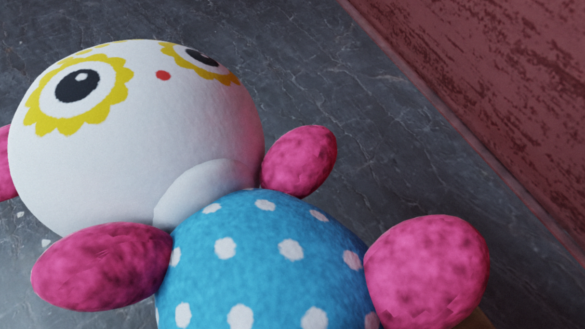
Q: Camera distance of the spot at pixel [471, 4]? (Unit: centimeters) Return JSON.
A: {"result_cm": 43.8}
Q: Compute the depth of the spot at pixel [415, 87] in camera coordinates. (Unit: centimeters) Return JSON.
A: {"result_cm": 52.8}
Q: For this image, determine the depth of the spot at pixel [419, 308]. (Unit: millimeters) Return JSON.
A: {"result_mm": 116}
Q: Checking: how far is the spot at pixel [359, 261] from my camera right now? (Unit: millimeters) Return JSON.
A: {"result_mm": 131}
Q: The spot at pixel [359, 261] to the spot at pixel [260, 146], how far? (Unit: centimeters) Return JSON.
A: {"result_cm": 6.7}
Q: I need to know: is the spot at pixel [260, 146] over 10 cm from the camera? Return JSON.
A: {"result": true}
